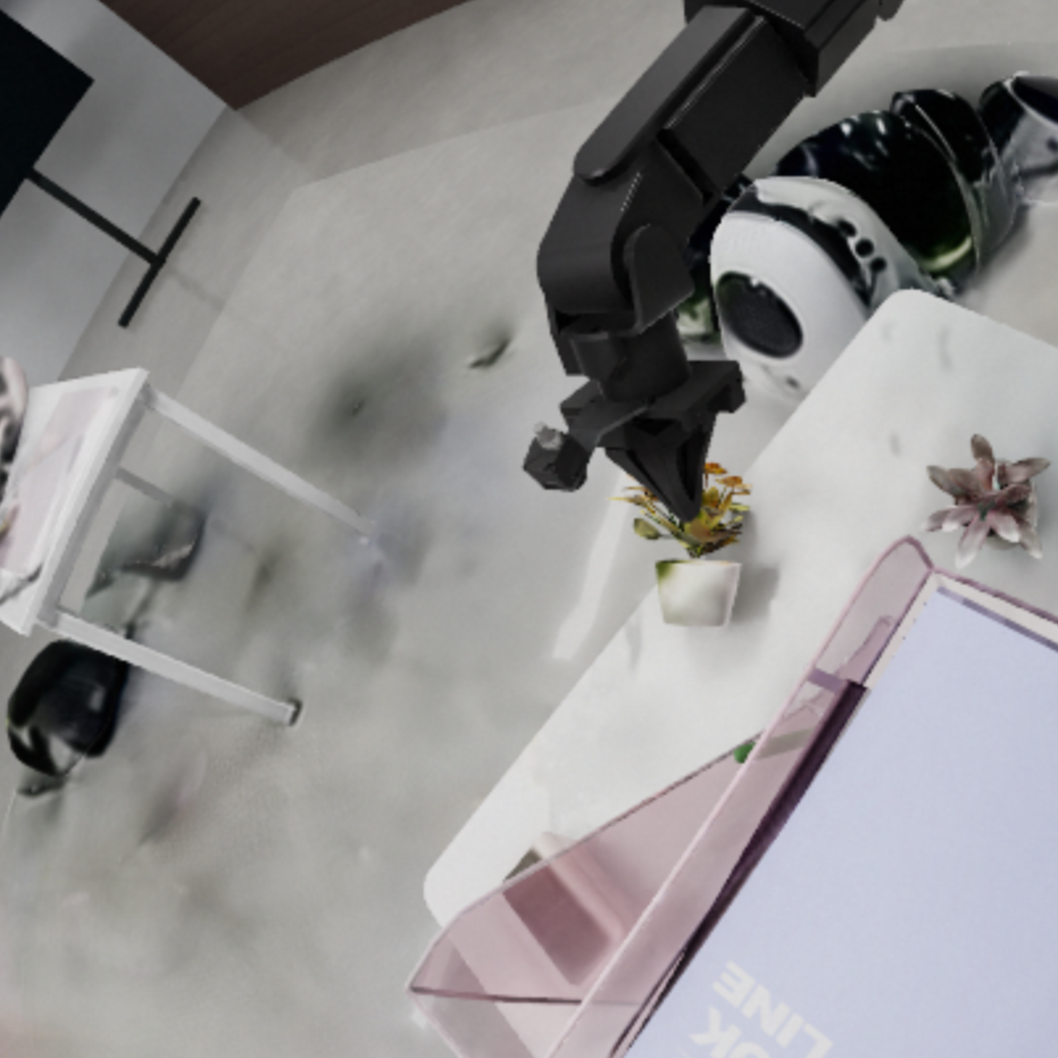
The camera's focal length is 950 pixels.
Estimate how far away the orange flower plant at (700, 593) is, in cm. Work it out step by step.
Physical span ≈ 5.7 cm
Endpoints: (658, 591), (733, 595)
Span in pixels = √((733 - 658)² + (595 - 591)²) = 75 px
Distance = focal length × physical span / span in pixels = 950 × 5.7 / 75 = 72.2 cm
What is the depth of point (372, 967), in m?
1.824
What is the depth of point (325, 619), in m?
2.273
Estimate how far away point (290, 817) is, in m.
2.104
